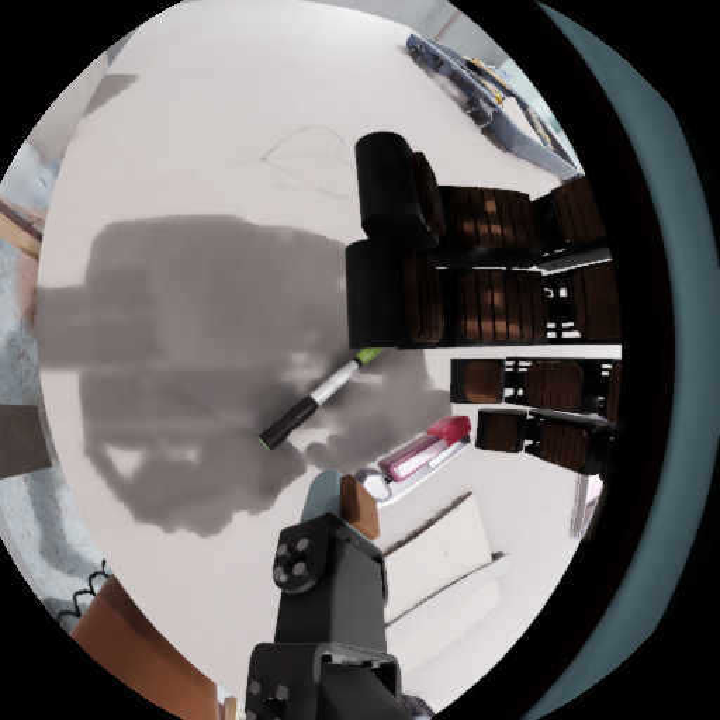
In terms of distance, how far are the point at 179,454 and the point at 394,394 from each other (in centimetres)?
11.2

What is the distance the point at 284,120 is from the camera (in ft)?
0.491

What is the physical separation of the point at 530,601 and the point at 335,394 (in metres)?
0.308

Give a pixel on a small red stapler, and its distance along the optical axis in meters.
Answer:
[402,474], 0.100 meters

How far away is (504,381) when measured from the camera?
4.31 inches

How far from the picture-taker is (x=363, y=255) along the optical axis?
0.151ft

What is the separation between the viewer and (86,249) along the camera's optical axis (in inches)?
3.56

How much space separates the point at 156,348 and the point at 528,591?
1.180ft

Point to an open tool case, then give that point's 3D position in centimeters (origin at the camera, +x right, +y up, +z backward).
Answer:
(499, 124), at (18.9, 31.8, -24.2)

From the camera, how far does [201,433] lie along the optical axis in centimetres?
10.7

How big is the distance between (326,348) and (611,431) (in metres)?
0.132

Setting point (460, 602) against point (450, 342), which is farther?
point (460, 602)

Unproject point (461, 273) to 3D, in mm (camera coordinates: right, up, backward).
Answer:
(26, 22, -65)

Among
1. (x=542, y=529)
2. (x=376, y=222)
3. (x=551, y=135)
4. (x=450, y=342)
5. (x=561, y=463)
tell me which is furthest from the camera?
(x=551, y=135)

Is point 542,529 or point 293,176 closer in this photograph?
point 293,176

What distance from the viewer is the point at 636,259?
0.024m

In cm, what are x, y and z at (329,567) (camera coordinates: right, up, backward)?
(-0.7, -4.9, -5.2)

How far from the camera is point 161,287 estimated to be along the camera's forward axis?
0.354 feet

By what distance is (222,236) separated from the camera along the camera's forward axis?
0.405 ft
